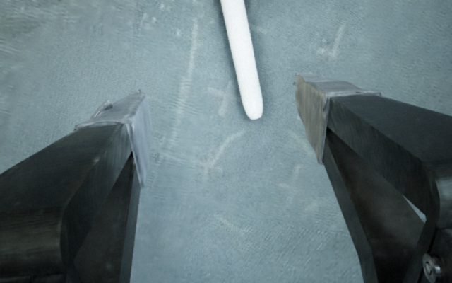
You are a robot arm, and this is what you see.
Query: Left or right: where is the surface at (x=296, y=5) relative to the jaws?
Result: Easy: right.
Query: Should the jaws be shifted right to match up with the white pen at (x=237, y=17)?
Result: Yep
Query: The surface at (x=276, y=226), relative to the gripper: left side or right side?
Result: Looks like right.
